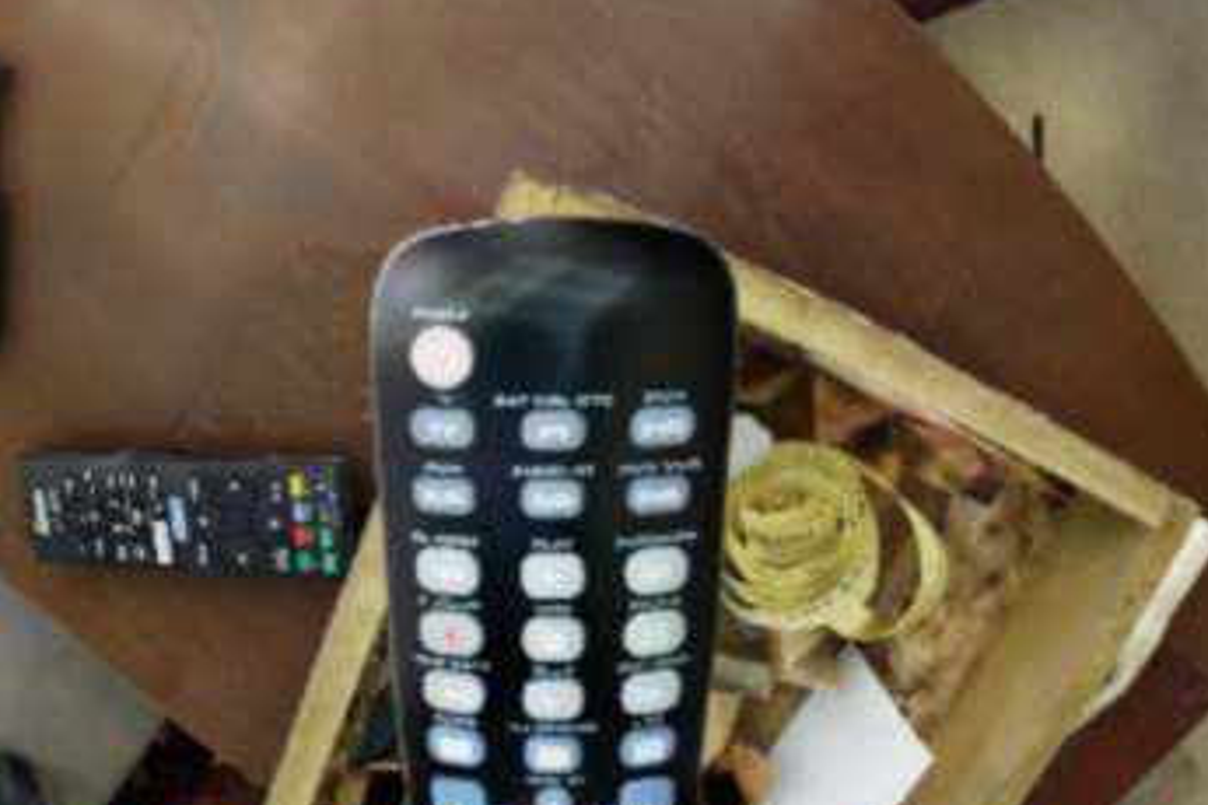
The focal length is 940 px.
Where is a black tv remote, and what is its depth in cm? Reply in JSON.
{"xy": [600, 421], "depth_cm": 11.9}
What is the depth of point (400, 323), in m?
0.118
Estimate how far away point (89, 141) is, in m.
0.292
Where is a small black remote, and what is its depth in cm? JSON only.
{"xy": [173, 488], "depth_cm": 31.1}
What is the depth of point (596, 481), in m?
0.121
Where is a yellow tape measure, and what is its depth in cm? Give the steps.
Position in the image: (786, 540)
Endpoints: (824, 622), (849, 455)
Size in pixels = sqrt((849 - 824)^2 + (622 - 455)^2) = 169 px
Real size: about 5.5 cm
Depth = focal length * real size / size in pixels = 940 * 5.5 / 169 = 30.6 cm
